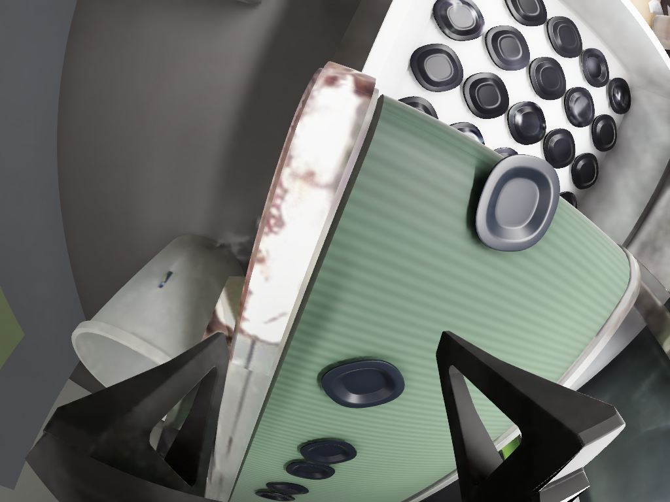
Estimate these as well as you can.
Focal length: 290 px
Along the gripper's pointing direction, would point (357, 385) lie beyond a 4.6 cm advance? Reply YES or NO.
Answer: YES
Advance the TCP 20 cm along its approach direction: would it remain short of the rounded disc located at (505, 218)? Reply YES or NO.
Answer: NO
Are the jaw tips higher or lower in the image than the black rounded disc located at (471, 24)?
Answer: lower
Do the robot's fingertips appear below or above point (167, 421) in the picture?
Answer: above
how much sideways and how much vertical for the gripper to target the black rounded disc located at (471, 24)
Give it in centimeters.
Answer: 16.5 cm right, then 22.5 cm up
